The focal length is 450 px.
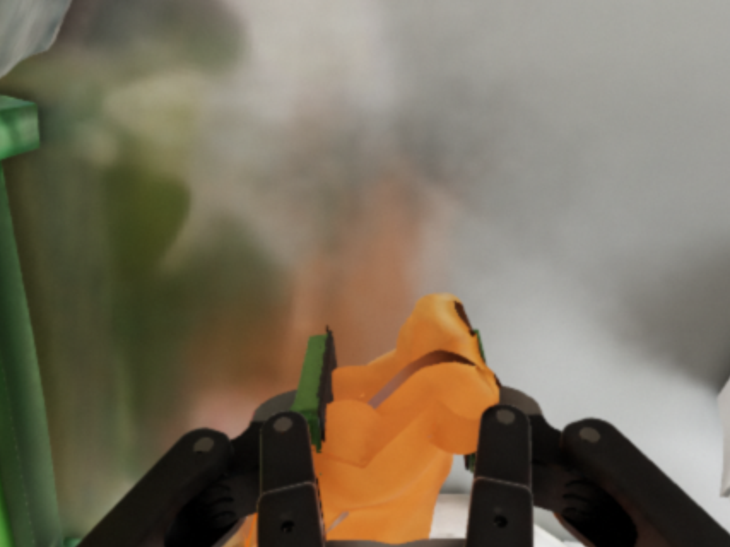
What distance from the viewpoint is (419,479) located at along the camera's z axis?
155 millimetres

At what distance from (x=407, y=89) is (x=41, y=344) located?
211 millimetres

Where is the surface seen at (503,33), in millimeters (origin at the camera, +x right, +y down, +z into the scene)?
(50, -85, 159)

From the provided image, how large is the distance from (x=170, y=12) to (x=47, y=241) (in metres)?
0.112

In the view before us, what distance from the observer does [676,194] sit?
0.599 feet

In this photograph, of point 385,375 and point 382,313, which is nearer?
point 385,375

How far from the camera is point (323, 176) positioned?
0.185 metres

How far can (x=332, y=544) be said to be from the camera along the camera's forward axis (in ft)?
0.289

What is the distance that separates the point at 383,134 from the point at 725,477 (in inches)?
8.68

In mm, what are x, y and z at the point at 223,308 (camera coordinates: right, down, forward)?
(-66, 17, 215)

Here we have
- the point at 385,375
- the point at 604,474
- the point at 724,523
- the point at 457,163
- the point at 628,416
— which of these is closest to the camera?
the point at 604,474

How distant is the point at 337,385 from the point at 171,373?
128 mm

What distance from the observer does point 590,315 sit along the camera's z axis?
210 millimetres

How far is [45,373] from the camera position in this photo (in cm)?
23.6

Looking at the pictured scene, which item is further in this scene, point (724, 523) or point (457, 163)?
point (724, 523)

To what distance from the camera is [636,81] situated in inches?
6.45

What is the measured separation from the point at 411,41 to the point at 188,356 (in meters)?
0.176

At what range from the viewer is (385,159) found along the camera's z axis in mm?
181

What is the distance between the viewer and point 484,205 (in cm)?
18.8

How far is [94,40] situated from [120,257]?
0.086 metres

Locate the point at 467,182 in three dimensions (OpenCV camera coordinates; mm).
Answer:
(42, -38, 183)

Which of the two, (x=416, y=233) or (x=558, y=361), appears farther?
(x=558, y=361)

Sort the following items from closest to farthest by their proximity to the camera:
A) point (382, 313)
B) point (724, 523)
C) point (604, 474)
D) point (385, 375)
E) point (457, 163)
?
1. point (604, 474)
2. point (385, 375)
3. point (457, 163)
4. point (382, 313)
5. point (724, 523)
